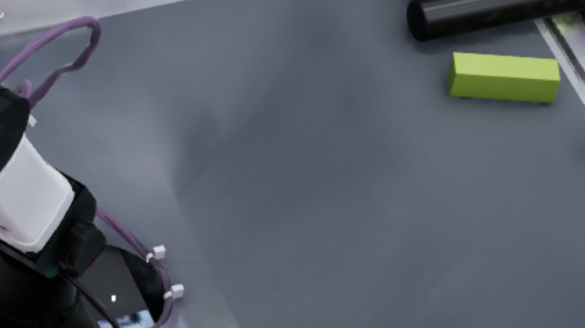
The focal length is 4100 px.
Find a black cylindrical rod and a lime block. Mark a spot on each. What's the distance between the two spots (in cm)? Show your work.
Black cylindrical rod: at (467, 7), depth ≈ 311.9 cm
Lime block: at (540, 79), depth ≈ 308.3 cm
Offset in the image plane ≈ 7.3 cm
Depth offset = 311.9 - 308.3 = 3.6 cm
Distance = √(offset in the image plane² + depth offset²) = √(7.3² + 3.6²) = 8.1 cm
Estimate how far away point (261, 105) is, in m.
3.073
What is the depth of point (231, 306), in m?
2.933
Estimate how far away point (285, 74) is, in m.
3.098
